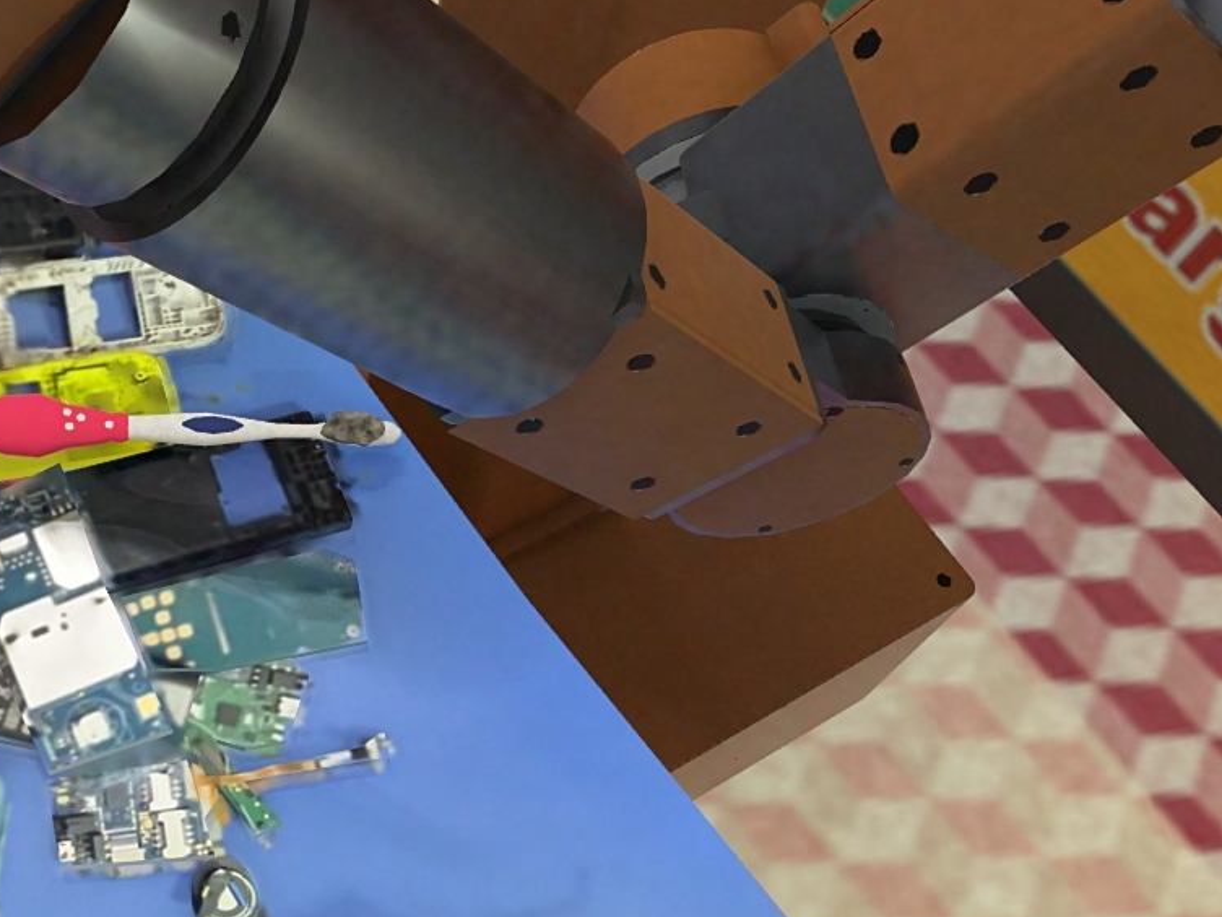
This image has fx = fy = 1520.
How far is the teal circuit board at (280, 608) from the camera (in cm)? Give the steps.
Real size ≈ 8.2 cm
Endpoints: (135, 638), (360, 593)
Apparent size = sqrt((360 - 135)^2 + (638 - 593)^2) = 229 px
Distance = focal length * real size / apparent size = 1520 * 8.2 / 229 = 54.4 cm
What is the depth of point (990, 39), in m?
0.303
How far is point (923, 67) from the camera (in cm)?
31.3
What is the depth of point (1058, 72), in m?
0.290
